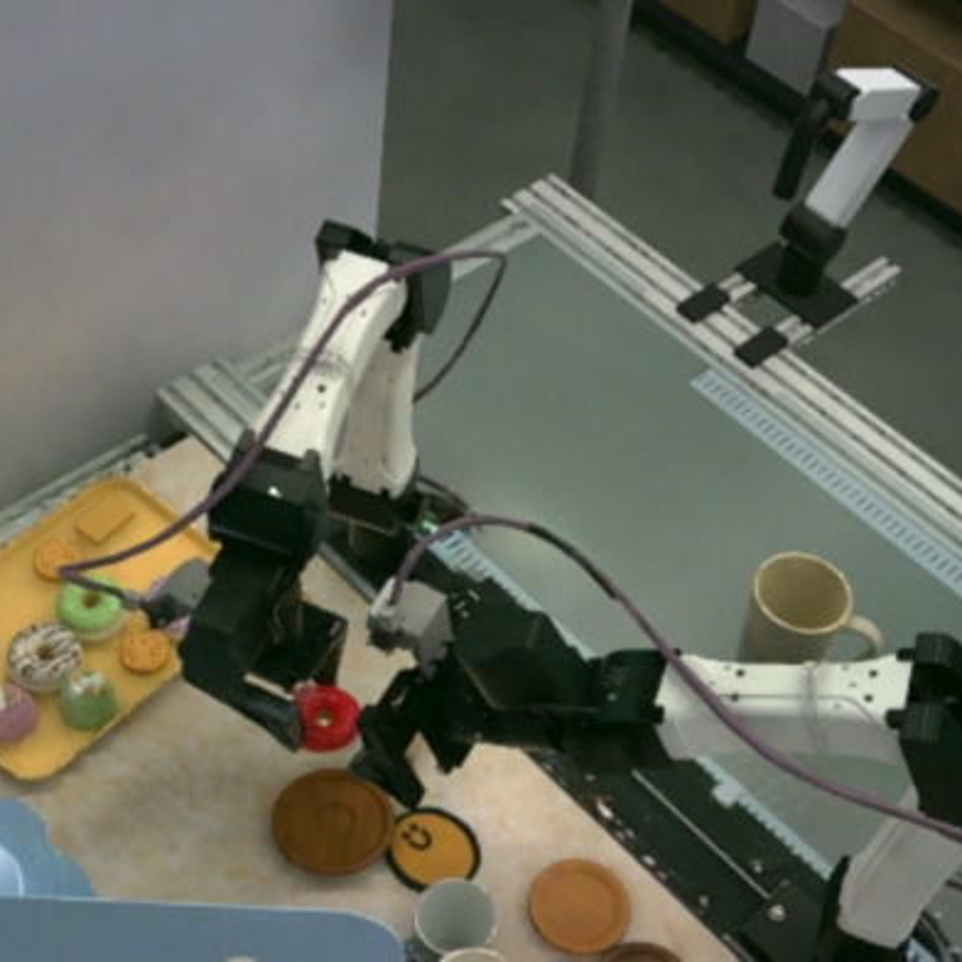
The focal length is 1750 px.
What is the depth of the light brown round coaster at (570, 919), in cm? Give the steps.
True size: about 9.0 cm
Edge pixels: (527, 908), (630, 908)
Size in pixels = 630 - 527 = 103 px
Distance = focal length * true size / size in pixels = 1750 * 9.0 / 103 = 152.9 cm
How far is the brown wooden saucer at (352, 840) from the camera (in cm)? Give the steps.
True size: about 10.9 cm
Edge pixels: (270, 822), (394, 822)
Size in pixels = 394 - 270 = 124 px
Distance = focal length * true size / size in pixels = 1750 * 10.9 / 124 = 153.8 cm
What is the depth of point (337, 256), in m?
1.377
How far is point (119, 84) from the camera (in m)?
1.561
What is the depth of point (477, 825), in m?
1.574
